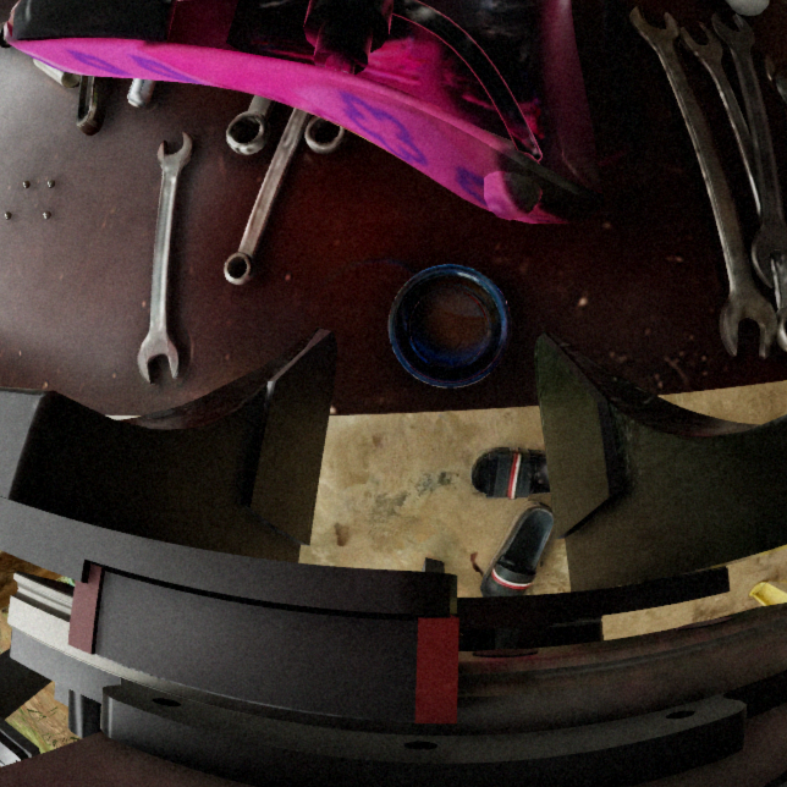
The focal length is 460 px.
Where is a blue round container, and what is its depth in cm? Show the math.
Location: (451, 334)
Endpoints: (388, 325), (512, 325)
Apparent span = 512 − 388 = 124 px
Real span ≈ 4.3 cm
Distance from the camera = focal length × real span ÷ apparent span = 460 × 4.3 ÷ 124 = 16.0 cm
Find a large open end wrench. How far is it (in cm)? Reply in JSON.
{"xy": [692, 110], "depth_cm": 16.5}
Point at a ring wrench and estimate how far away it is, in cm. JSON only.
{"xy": [274, 185], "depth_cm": 17.3}
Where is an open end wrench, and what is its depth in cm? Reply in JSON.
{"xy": [158, 328], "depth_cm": 17.3}
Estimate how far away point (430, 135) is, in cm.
10.4
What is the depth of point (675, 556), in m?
0.057
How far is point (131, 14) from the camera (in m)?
0.088
